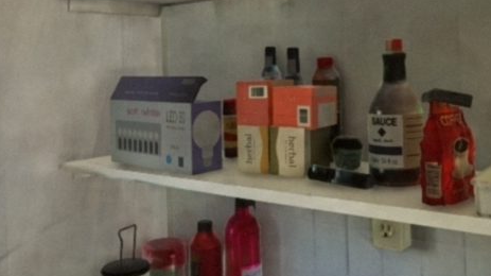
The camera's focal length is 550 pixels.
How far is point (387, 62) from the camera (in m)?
0.88
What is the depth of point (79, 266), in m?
1.27
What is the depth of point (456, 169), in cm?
72.8
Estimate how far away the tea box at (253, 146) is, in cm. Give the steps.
Actual size ≈ 8.5 cm
Edge pixels: (253, 125), (253, 172)
Size in pixels = 172 − 125 = 47 px
Distance = focal length × actual size / size in pixels = 550 × 8.5 / 47 = 99.5 cm
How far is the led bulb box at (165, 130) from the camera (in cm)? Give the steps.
Actual size ≈ 18.2 cm
Edge pixels: (165, 76), (165, 170)
Size in pixels = 170 − 76 = 94 px
Distance = focal length × actual size / size in pixels = 550 × 18.2 / 94 = 106.5 cm
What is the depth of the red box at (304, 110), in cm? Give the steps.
Actual size ≈ 7.1 cm
Edge pixels: (304, 85), (304, 127)
Size in pixels = 127 − 85 = 42 px
Distance = focal length × actual size / size in pixels = 550 × 7.1 / 42 = 93.0 cm
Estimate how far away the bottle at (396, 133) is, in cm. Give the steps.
Actual size ≈ 22.9 cm
Edge pixels: (396, 39), (396, 186)
Size in pixels = 186 − 39 = 147 px
Distance = focal length × actual size / size in pixels = 550 × 22.9 / 147 = 85.7 cm
